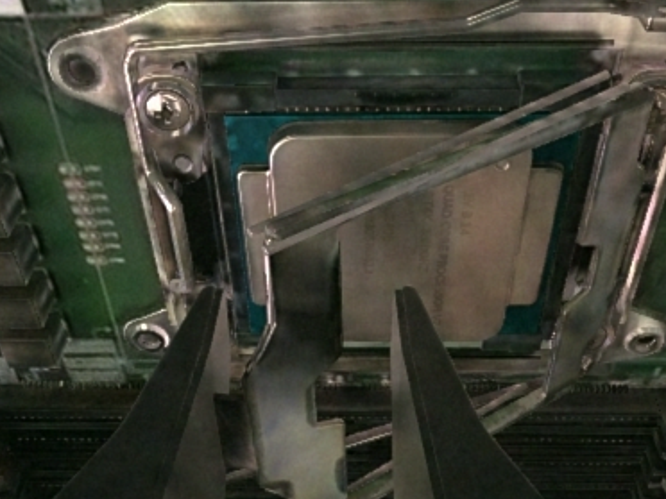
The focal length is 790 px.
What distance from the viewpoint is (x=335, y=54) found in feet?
0.38

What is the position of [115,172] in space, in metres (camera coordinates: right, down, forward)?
(-0.035, -0.012, 0.129)

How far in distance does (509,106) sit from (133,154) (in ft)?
0.18

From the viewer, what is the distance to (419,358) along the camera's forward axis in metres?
0.09

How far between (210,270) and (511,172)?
0.179 feet

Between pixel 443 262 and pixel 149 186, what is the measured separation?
48mm

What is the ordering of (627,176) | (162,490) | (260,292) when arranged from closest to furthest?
(162,490) < (627,176) < (260,292)

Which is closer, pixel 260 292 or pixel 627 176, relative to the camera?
pixel 627 176

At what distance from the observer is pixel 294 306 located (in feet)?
0.29

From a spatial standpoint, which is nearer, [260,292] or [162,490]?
[162,490]

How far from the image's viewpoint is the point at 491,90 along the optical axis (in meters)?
0.11

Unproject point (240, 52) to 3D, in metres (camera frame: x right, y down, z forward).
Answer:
(-0.013, -0.028, 0.115)

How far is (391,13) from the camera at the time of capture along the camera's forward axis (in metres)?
0.11

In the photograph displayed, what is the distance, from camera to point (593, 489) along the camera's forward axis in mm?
171

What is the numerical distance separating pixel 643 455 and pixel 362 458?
0.06 m

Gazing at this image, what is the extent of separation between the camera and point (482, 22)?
0.10m

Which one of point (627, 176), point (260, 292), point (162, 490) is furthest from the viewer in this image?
point (260, 292)

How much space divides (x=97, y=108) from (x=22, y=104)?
0.01 m

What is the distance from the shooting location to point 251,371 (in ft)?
0.30

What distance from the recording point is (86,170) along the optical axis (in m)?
0.13

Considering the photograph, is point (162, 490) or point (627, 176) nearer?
point (162, 490)

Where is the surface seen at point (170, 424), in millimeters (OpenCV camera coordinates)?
(-17, 18, 81)

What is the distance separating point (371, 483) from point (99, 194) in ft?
0.21
